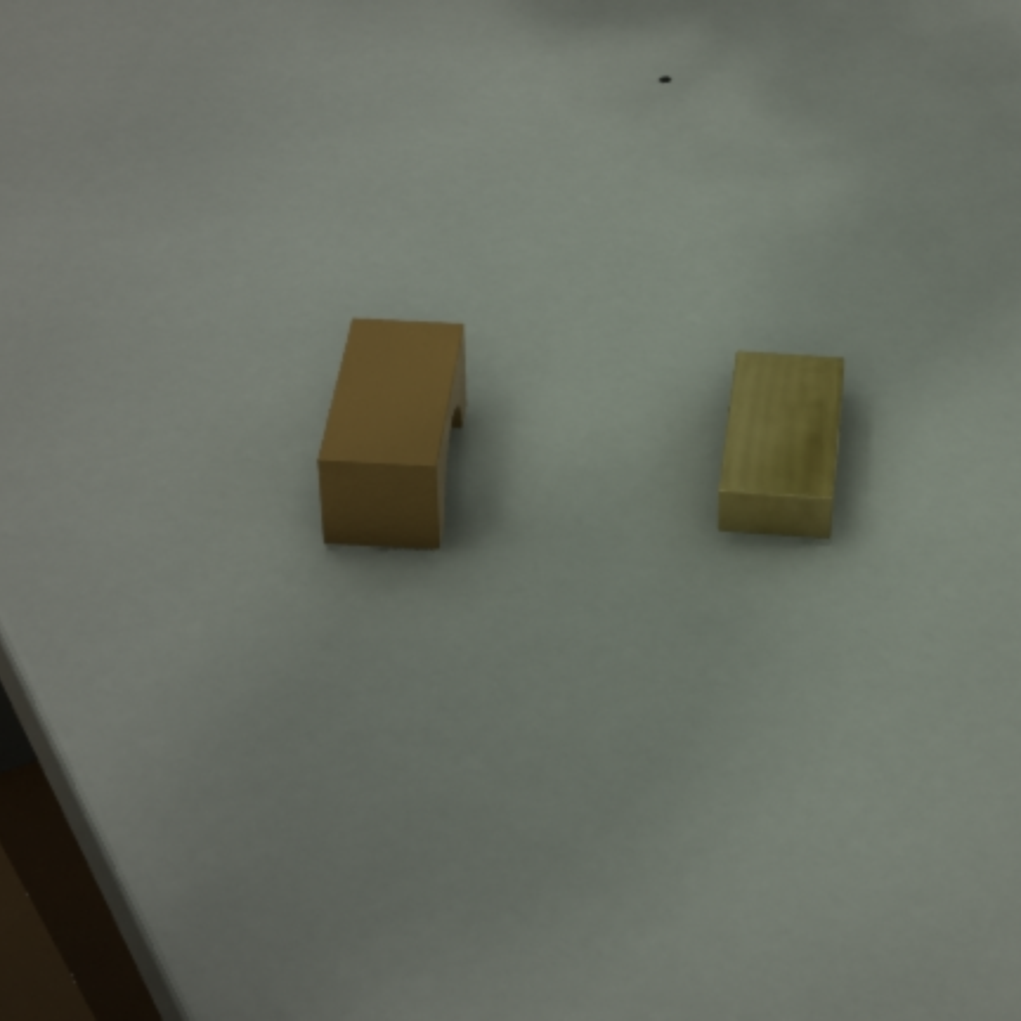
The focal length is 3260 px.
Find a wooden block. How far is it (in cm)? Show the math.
Pixel: (762, 433)
Endpoints: (725, 439), (838, 449)
Size in pixels = √((838 - 725)² + (449 - 439)²) = 113 px
Actual size ≈ 2.8 cm
Depth = focal length × actual size / size in pixels = 3260 × 2.8 / 113 = 80.8 cm
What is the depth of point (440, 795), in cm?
73.1
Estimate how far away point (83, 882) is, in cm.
172.8
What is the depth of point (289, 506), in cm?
80.9
